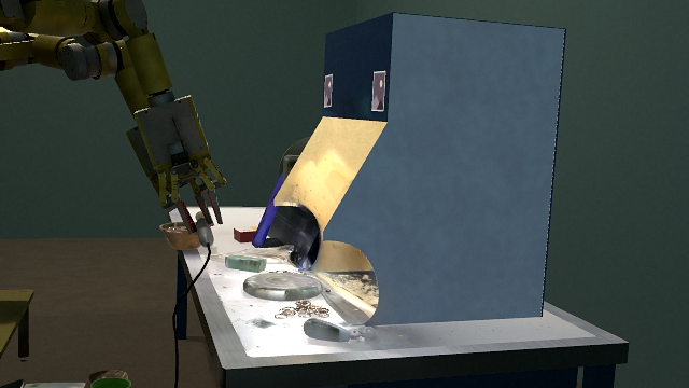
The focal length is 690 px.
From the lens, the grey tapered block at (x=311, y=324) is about 89.5 cm away.
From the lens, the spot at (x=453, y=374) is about 87.7 cm away.
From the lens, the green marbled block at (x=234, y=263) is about 126.6 cm away.
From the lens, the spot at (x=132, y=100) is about 122.5 cm away.
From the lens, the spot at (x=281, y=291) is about 107.2 cm away.
